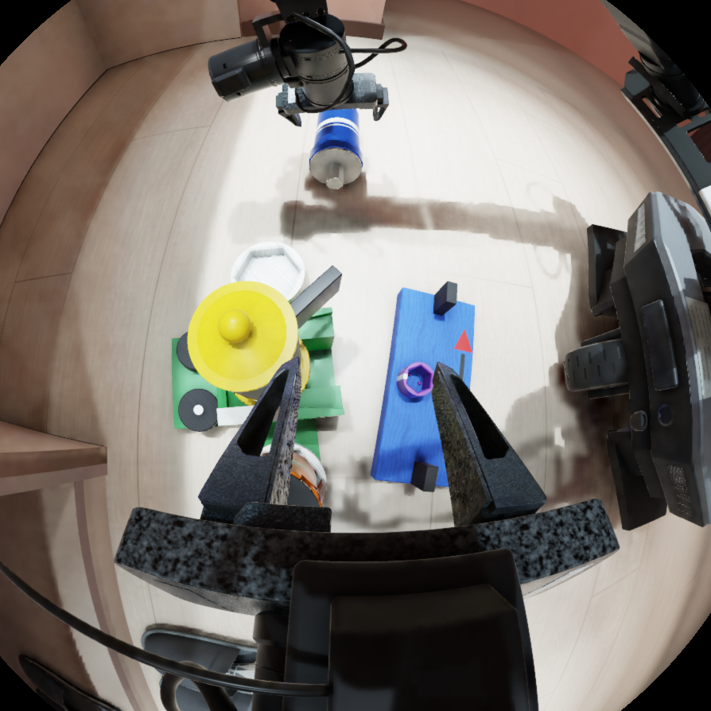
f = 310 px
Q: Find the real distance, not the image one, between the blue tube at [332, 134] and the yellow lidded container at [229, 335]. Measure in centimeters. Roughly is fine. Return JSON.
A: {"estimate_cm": 39}
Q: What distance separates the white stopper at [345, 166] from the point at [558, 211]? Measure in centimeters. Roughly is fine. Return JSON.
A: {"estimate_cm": 47}
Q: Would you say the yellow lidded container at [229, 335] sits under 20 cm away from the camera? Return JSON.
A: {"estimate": true}
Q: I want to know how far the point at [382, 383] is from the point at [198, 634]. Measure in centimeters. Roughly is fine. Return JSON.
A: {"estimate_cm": 45}
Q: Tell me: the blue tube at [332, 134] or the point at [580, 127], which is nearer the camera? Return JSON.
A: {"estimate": "blue tube at [332, 134]"}
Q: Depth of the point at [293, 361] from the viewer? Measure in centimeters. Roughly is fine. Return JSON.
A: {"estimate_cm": 12}
